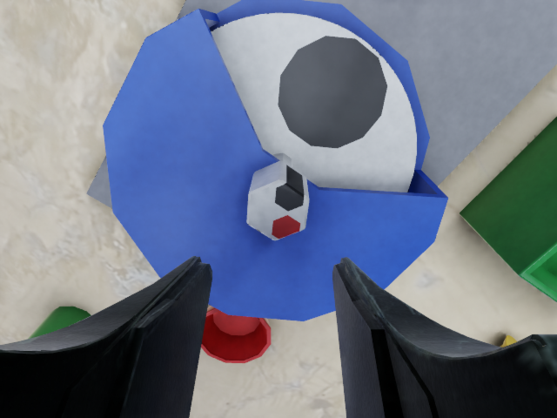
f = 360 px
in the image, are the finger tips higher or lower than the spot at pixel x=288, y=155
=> Lower.
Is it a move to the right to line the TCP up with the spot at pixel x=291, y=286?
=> Yes.
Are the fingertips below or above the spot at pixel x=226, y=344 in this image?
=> Above.
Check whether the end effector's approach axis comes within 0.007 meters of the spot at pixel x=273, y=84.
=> No.
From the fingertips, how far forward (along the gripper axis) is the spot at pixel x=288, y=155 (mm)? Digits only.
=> 83
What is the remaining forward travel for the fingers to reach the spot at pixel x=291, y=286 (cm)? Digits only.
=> 2.5
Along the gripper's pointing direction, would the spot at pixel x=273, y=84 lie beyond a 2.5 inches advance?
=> Yes.
